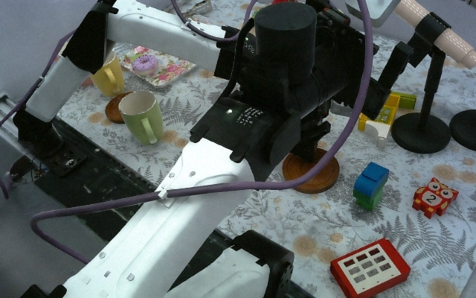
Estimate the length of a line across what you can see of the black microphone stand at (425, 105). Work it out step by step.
Real span ≈ 25.4 cm
Opposite edges: (417, 153), (442, 19)
Apparent span = sqrt((442 - 417)^2 + (153 - 19)^2) = 136 px
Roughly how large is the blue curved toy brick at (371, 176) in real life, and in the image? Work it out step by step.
Real span ≈ 5.9 cm
Opposite edges: (360, 192), (380, 165)
Apparent span = sqrt((380 - 360)^2 + (192 - 165)^2) = 34 px
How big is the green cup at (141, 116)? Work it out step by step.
Real span ≈ 12.1 cm
Opposite edges: (133, 92), (151, 145)
Apparent span = sqrt((151 - 133)^2 + (145 - 92)^2) = 56 px
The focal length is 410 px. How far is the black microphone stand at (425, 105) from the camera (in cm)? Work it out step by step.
Distance = focal length * real span / apparent span = 410 * 25.4 / 136 = 76.6 cm
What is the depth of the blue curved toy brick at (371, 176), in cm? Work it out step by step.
Distance = focal length * real span / apparent span = 410 * 5.9 / 34 = 71.1 cm
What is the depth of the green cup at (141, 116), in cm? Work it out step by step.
Distance = focal length * real span / apparent span = 410 * 12.1 / 56 = 88.6 cm
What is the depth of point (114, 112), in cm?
100.5
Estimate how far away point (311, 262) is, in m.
0.68
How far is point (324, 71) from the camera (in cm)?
43.7
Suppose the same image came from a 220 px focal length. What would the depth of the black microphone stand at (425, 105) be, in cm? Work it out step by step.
Distance = focal length * real span / apparent span = 220 * 25.4 / 136 = 41.1 cm
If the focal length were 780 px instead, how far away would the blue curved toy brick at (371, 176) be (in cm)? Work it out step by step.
Distance = focal length * real span / apparent span = 780 * 5.9 / 34 = 135.4 cm
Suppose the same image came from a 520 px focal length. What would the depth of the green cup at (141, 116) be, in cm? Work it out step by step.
Distance = focal length * real span / apparent span = 520 * 12.1 / 56 = 112.4 cm
